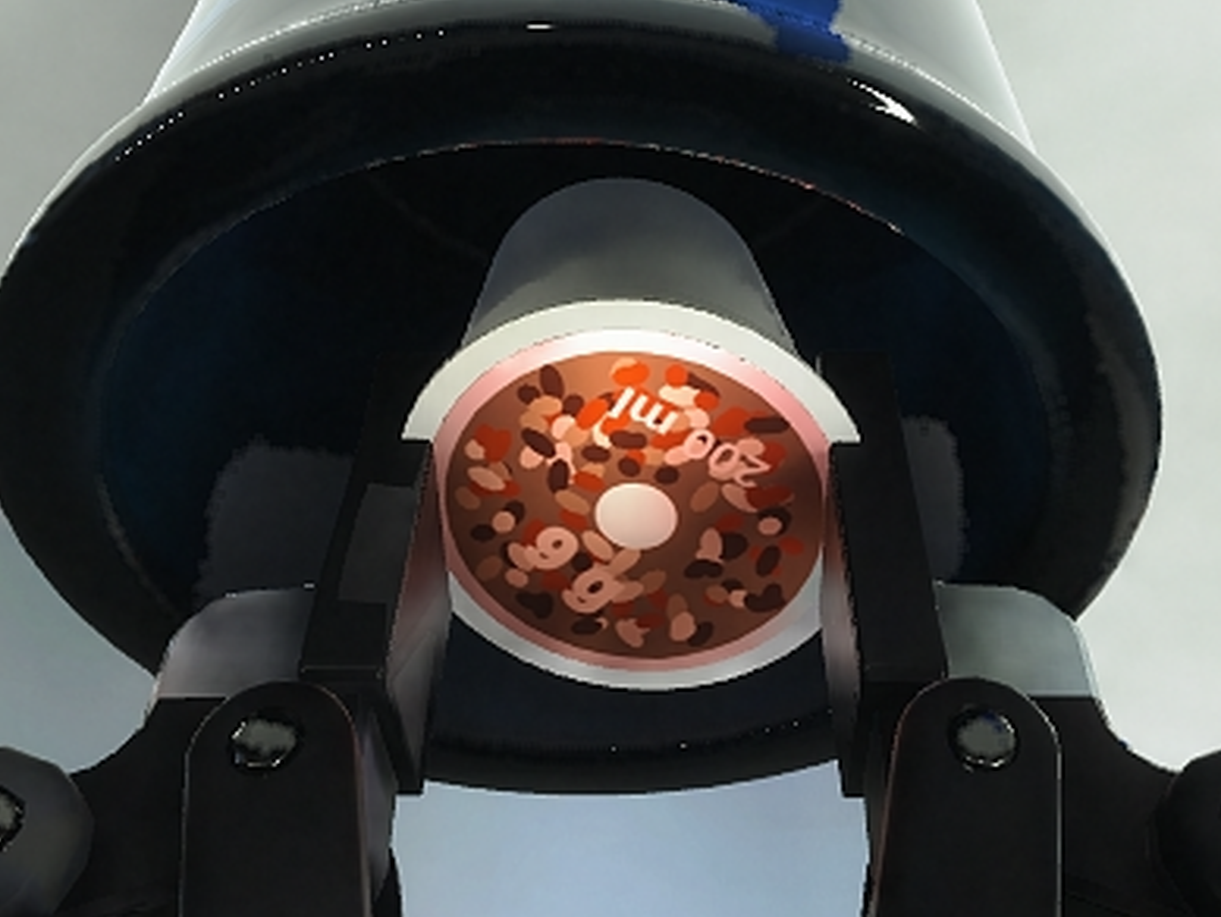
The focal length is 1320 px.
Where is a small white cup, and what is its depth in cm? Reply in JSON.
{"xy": [688, 406], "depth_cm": 11.8}
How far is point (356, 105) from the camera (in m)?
0.09
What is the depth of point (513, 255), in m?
0.14
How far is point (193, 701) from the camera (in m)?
0.10
